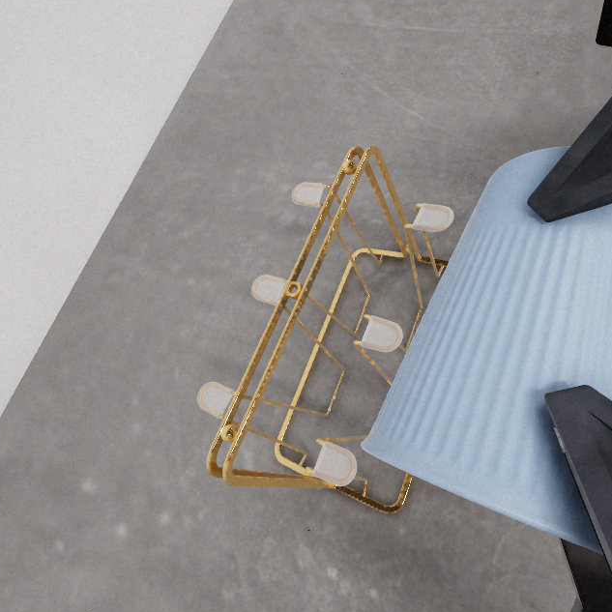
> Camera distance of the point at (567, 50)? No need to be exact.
44 centimetres
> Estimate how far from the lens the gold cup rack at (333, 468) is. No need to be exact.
23 centimetres
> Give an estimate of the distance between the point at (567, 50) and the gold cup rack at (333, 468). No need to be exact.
50 centimetres
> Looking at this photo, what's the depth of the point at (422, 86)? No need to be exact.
50 centimetres
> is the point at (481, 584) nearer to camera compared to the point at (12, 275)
yes
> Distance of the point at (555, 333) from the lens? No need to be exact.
10 centimetres
